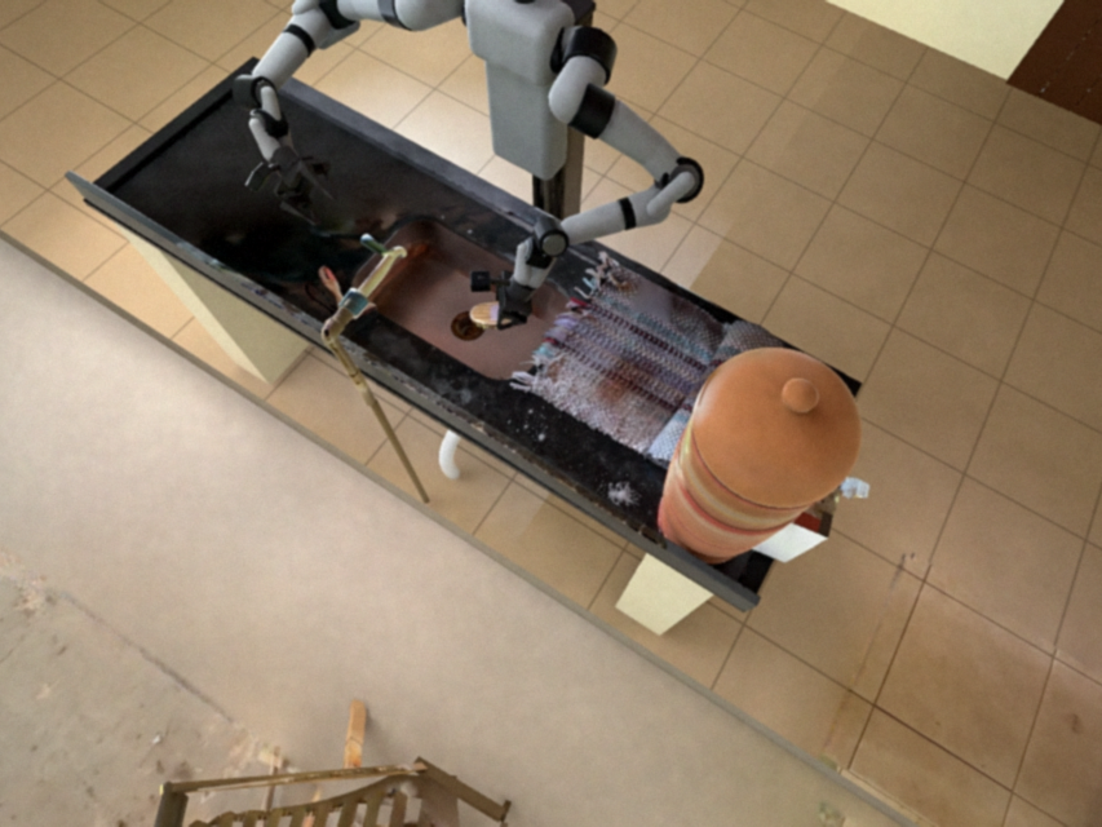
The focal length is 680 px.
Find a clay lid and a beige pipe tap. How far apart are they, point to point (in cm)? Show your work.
Clay lid: at (809, 433), depth: about 87.6 cm
Beige pipe tap: at (354, 301), depth: about 126.1 cm
Offset in the image plane: about 75.9 cm
Depth offset = 126.1 - 87.6 = 38.5 cm
Distance = sqrt(offset in the image plane^2 + depth offset^2) = sqrt(75.9^2 + 38.5^2) = 85.1 cm
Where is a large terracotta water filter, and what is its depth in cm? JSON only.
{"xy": [700, 516], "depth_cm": 107.3}
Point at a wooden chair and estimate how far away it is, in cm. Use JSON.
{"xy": [442, 796], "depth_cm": 198.5}
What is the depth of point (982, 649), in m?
2.113
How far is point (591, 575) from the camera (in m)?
2.135
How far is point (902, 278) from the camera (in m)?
2.691
